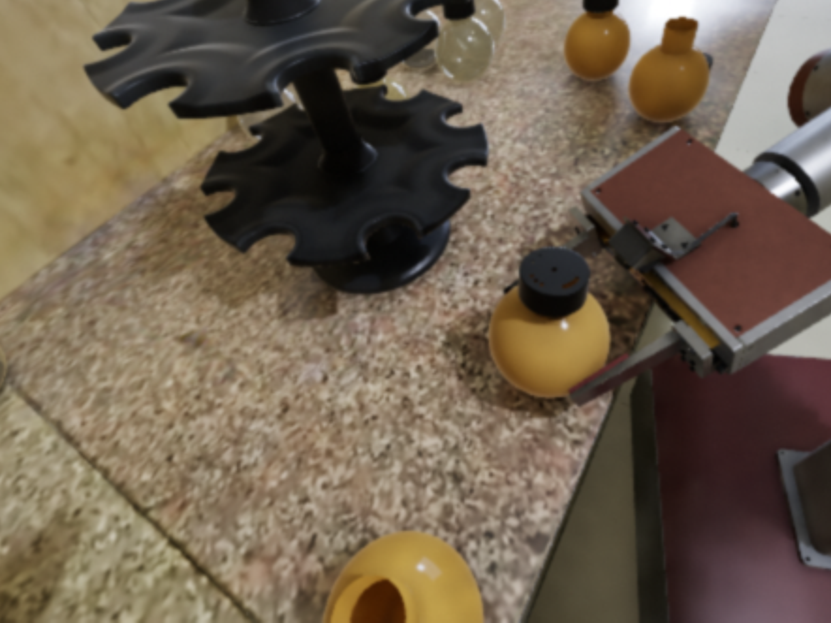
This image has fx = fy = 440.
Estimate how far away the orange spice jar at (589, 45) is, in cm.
52.1
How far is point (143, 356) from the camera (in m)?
0.399
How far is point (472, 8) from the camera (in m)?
0.550
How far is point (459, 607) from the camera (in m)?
0.207
